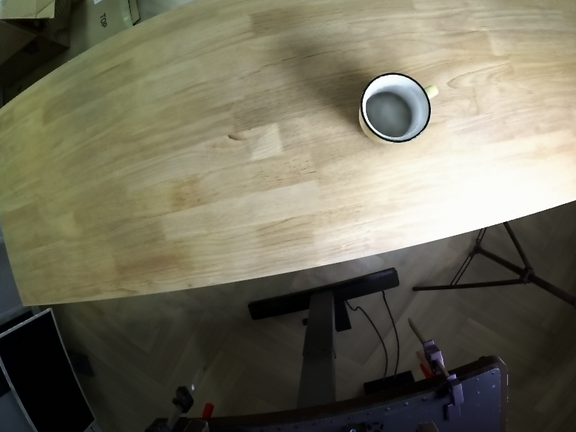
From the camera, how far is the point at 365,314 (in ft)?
4.017

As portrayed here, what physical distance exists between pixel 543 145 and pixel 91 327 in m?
1.947

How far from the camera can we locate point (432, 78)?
1.476ft

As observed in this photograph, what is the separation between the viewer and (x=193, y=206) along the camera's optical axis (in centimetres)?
52.7

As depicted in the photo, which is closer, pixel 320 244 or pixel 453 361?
pixel 320 244

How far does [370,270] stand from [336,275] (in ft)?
0.440

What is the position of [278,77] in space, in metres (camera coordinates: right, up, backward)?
(-0.018, 0.222, -0.481)

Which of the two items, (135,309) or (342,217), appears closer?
(342,217)

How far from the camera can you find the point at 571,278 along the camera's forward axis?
109.0cm

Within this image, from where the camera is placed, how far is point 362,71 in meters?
0.463

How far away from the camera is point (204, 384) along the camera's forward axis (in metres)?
1.380

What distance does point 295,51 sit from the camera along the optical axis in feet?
1.548

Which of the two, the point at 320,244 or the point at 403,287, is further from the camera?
the point at 403,287

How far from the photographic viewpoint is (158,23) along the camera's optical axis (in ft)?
1.617

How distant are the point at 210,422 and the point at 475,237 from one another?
1.141 meters

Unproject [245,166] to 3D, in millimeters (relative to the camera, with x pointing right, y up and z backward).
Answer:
(-69, 79, -507)

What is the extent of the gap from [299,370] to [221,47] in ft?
4.187
